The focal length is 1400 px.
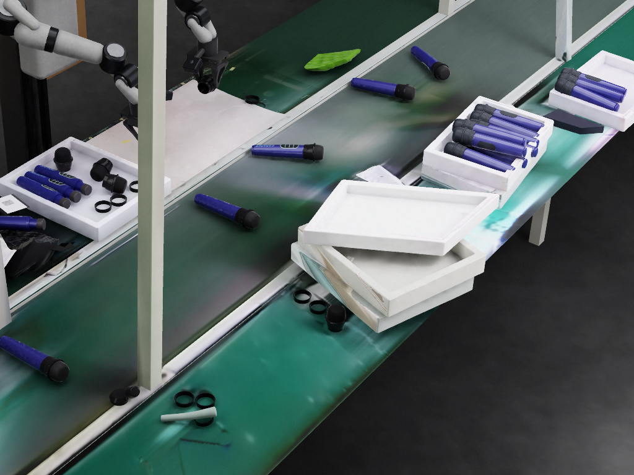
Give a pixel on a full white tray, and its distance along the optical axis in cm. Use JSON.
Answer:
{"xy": [487, 154], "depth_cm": 379.6}

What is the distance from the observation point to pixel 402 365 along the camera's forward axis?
169.94 inches

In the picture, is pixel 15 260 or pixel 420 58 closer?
pixel 15 260

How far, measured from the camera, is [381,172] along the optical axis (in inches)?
151.44

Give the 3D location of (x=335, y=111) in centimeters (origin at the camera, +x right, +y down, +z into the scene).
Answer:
(5.6, -37.2, 412.2)

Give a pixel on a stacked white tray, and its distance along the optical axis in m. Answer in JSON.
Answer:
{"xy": [371, 222], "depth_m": 3.381}

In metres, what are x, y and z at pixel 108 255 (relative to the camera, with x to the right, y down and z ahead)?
(-0.521, 0.046, 3.494)

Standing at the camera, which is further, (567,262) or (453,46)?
(567,262)

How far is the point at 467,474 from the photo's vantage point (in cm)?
394.3

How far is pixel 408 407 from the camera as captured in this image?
416.1 centimetres

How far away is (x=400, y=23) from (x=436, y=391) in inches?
48.01

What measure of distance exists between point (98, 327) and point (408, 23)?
1.799 m

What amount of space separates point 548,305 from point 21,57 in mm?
1861

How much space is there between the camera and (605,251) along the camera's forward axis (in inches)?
191.19

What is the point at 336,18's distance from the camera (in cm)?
459.6

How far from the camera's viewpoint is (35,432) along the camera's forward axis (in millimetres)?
2970

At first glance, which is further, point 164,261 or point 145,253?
point 164,261

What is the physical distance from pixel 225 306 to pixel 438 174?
781 millimetres

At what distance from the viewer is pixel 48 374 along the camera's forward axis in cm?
307.7

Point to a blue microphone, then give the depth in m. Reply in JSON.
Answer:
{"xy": [314, 151], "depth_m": 3.854}
